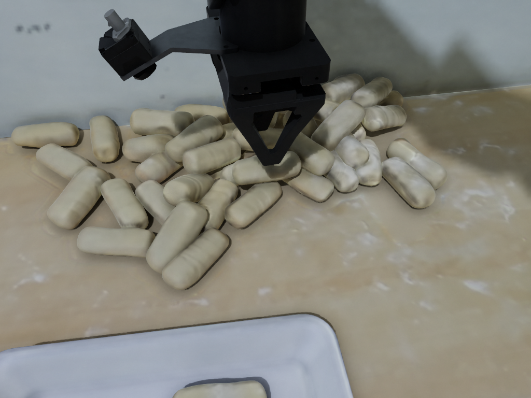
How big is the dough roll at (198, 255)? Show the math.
True size ≈ 6.5 cm
Edge pixels: (169, 285), (222, 232)
Size in the image = √((222 − 169)² + (285 − 232)²) = 75 px
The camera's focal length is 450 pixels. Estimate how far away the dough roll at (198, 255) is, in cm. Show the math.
Depth = focal length × true size ÷ size in the image = 450 × 6.5 ÷ 75 = 39.0 cm
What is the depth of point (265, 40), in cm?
27.8
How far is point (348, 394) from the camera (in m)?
0.291
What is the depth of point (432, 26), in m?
0.497
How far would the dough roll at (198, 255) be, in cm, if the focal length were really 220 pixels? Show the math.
Depth = focal length × true size ÷ size in the image = 220 × 6.5 ÷ 75 = 19.1 cm
